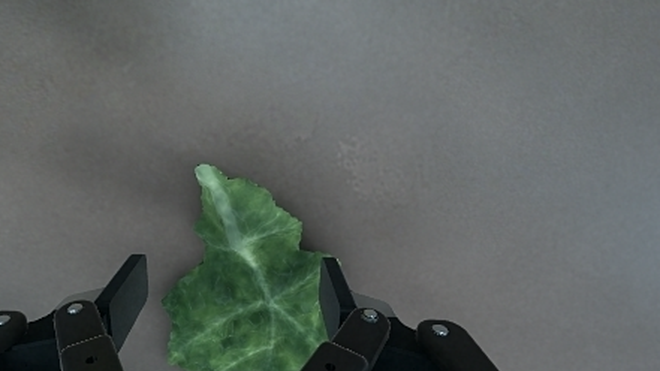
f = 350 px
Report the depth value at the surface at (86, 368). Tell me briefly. The depth is 2.8 inches.
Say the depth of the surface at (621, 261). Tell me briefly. The camera is 11.0 inches from the surface at (621, 261).
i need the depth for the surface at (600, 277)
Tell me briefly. The camera is 11.1 inches from the surface at (600, 277).
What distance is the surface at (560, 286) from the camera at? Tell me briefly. Its depth is about 10.9 inches.
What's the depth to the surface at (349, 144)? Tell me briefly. Roughly 8.6 inches from the viewpoint.
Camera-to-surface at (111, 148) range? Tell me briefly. Roughly 7.4 inches.
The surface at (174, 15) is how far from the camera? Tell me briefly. 7.0 inches, roughly.
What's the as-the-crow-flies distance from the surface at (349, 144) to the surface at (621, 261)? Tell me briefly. Around 7.8 inches, point to point.
